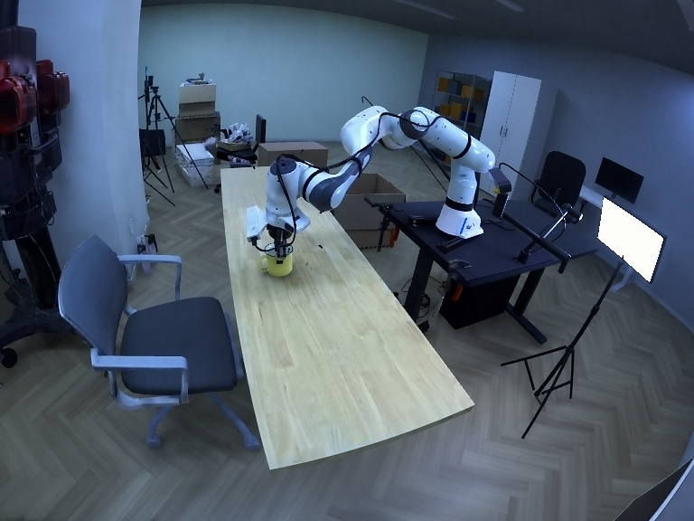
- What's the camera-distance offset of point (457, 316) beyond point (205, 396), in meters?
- Roughly 0.59 meters.
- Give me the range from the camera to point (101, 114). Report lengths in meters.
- Roughly 1.32 meters.
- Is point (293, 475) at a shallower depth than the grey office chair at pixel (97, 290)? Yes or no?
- No.
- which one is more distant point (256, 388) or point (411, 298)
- Point (411, 298).
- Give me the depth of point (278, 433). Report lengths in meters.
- Roughly 0.62 meters.
